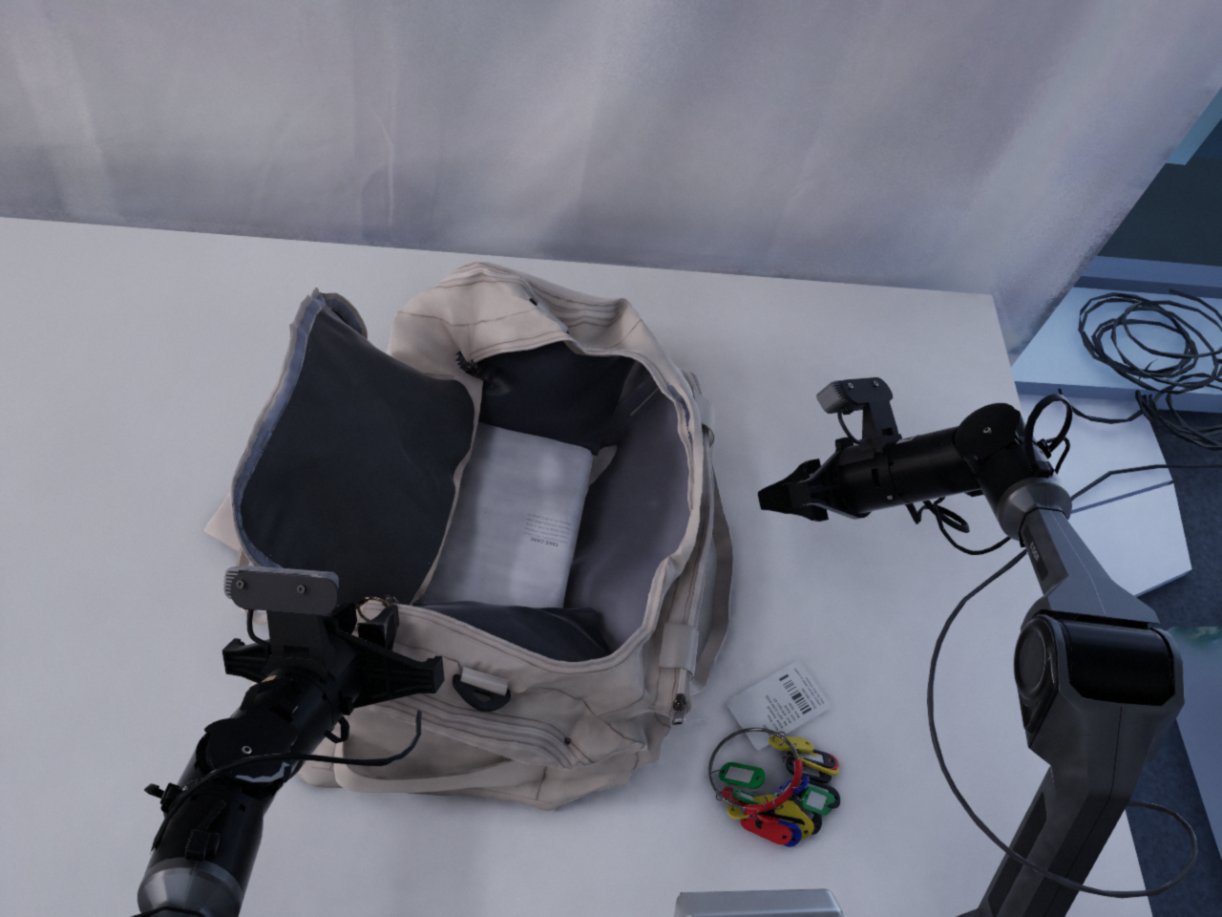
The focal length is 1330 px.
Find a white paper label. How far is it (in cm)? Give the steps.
Pixel: (783, 691)
Edge pixels: (763, 679), (793, 730)
Size in pixels = √((793 - 763)² + (730 - 679)²) = 59 px
Physical size ≈ 5.5 cm
Depth = focal length · physical size / size in pixels = 1330 · 5.5 / 59 = 124.0 cm
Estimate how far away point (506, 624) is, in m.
1.094
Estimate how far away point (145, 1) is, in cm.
119.1
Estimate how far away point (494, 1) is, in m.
1.214
